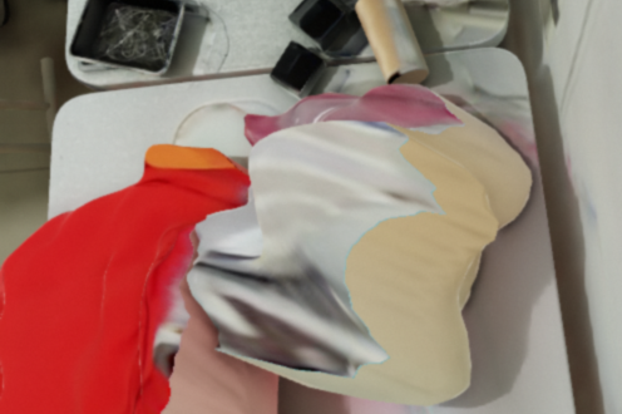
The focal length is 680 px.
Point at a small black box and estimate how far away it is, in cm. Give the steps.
Pixel: (316, 24)
Edge pixels: (300, 3), (337, 36)
Size in pixels = √((337 − 300)² + (36 − 3)²) = 50 px
True size ≈ 5.6 cm
Depth = focal length × true size / size in pixels = 680 × 5.6 / 50 = 76.2 cm
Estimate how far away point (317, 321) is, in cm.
59.1
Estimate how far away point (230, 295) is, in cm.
58.6
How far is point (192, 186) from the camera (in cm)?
67.0
